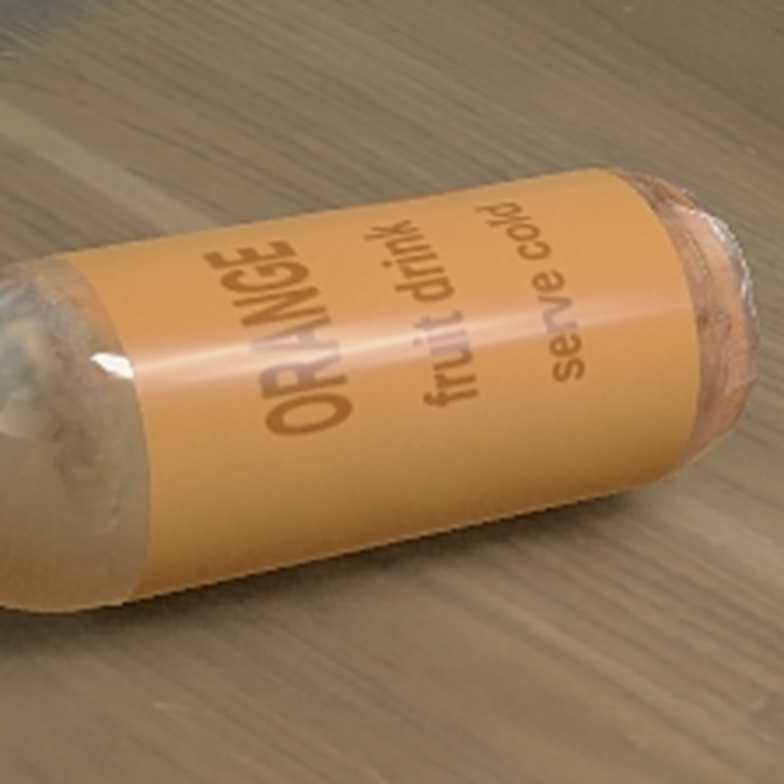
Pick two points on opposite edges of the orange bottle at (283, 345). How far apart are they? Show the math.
Physical span ≈ 6.7 cm
Opposite edges: (259, 220), (324, 556)
Span in the image = sqrt((324 - 259)^2 + (556 - 220)^2) = 342 px
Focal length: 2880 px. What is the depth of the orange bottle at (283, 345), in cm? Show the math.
Depth = focal length * physical span / span in the image = 2880 * 6.7 / 342 = 56.4 cm
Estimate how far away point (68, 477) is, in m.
0.526
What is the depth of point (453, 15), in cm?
76.0
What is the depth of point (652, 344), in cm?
58.1
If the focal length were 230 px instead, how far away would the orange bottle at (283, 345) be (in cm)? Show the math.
Depth = focal length * physical span / span in the image = 230 * 6.7 / 342 = 4.5 cm
